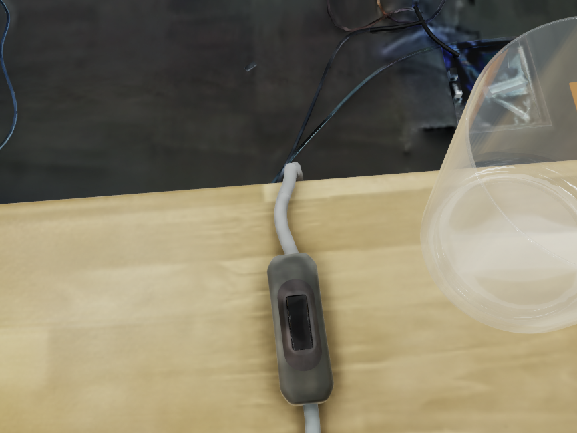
**Question:** What's the physical length of the inline switch at [309, 343], in mm?
**Answer:** around 62 millimetres

**Question:** Hey, how wide's the inline switch at [309, 343], in mm?
**Answer:** around 21 millimetres

**Question:** How far from the camera would you say the inline switch at [309, 343] is, in mm?
**Answer:** around 224 millimetres

**Question:** In this picture, how far from the camera is the grey inline switch cable at [283, 227], in mm?
**Answer:** around 257 millimetres

